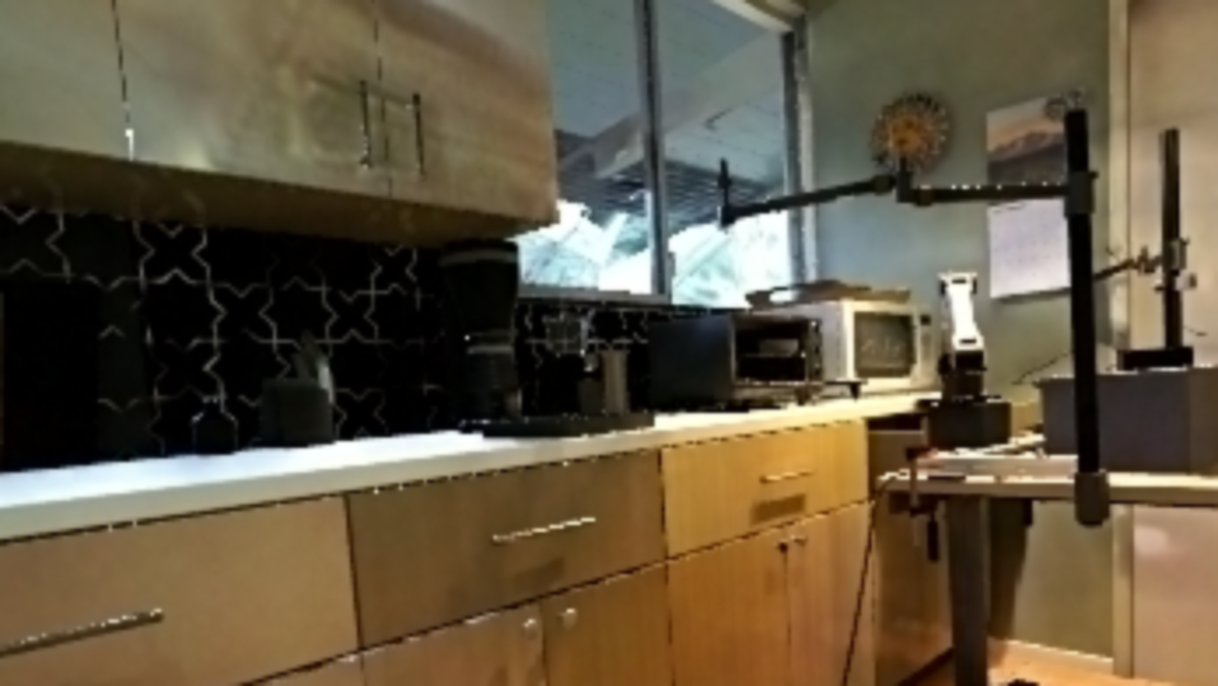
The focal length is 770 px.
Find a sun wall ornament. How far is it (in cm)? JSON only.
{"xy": [911, 124], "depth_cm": 268.7}
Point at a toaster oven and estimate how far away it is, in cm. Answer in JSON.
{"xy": [729, 376], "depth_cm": 196.4}
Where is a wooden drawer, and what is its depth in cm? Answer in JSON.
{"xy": [708, 505], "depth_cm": 157.3}
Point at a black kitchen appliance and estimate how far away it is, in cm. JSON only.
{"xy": [481, 306], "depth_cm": 166.4}
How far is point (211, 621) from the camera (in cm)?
90.9
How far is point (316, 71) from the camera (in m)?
1.252
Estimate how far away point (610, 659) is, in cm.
138.2
